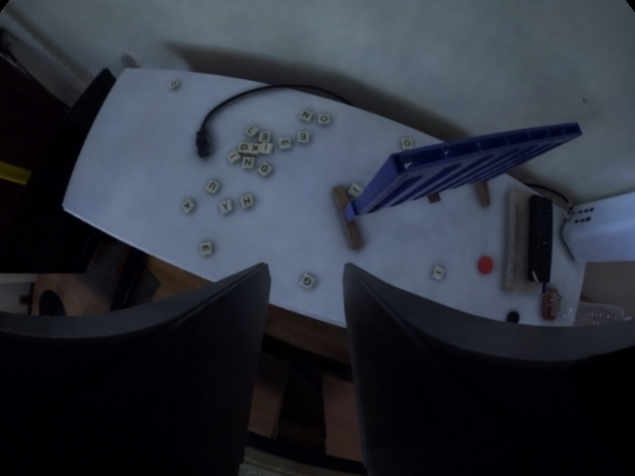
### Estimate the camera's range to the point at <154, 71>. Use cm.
43.2

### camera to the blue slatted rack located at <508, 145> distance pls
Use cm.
17.4

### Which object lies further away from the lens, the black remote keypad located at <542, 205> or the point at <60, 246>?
point at <60, 246>

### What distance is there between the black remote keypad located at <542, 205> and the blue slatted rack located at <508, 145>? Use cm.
32.7

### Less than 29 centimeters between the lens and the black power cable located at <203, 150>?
no

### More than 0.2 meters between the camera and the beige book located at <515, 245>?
yes

